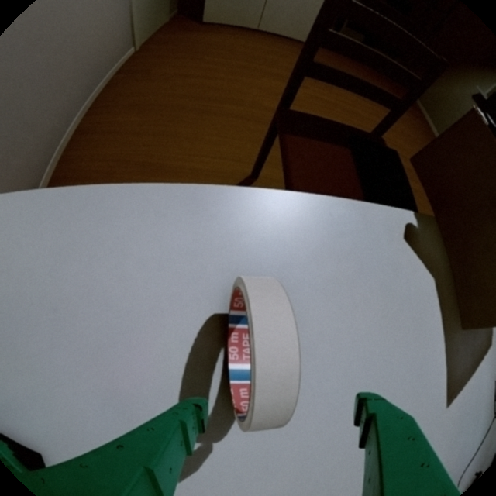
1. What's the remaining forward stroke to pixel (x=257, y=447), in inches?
3.4 inches
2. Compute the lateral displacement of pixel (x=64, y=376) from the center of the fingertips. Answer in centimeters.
15.4 centimeters left
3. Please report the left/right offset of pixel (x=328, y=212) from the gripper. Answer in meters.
0.081 meters right
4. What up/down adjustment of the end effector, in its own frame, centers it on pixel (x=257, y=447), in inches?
4.3 inches down
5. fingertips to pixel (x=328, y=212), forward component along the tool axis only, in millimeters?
142 millimeters
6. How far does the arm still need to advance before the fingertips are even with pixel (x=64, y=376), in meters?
0.065 meters
